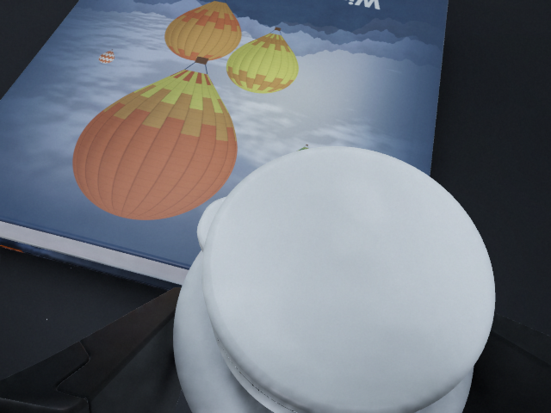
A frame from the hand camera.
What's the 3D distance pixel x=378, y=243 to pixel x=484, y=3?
35.6 cm
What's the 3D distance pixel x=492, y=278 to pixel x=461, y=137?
23.8 cm
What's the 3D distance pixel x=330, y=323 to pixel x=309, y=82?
19.5 cm
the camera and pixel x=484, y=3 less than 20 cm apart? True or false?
false
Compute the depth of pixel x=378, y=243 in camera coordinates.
6.3 cm
